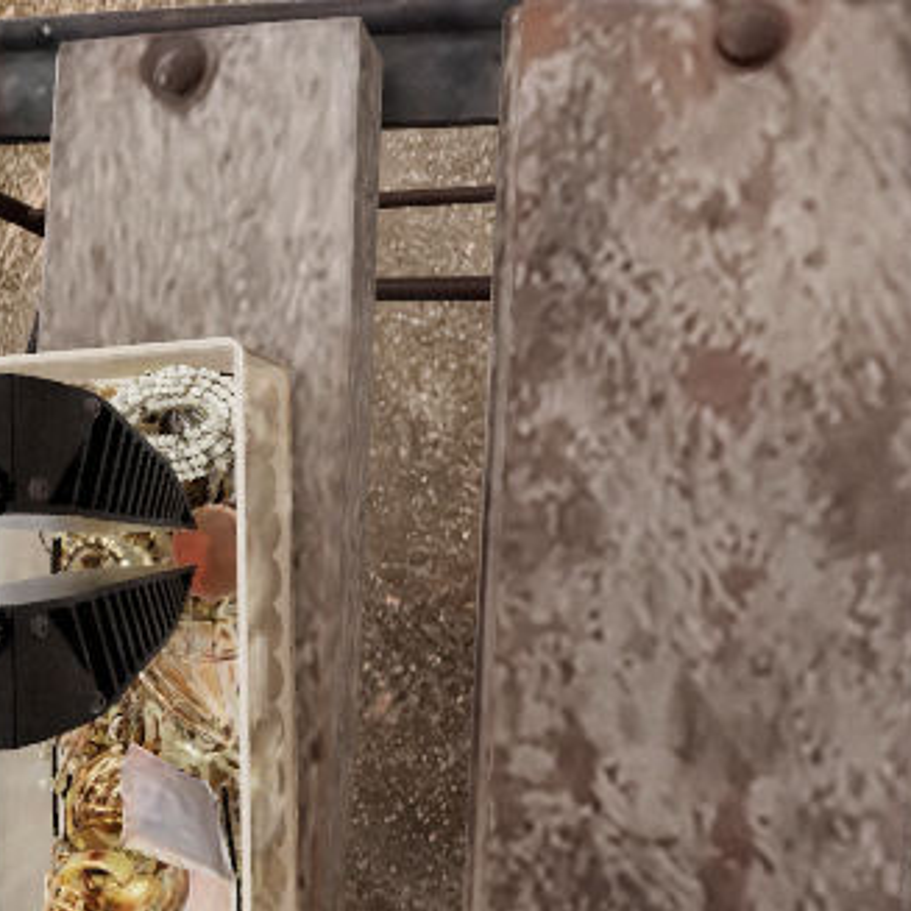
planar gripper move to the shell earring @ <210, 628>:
1.2 cm right, 2.0 cm down.
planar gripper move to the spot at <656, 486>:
11.9 cm right, 1.5 cm up.
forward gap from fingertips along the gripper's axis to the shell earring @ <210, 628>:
1.1 cm.
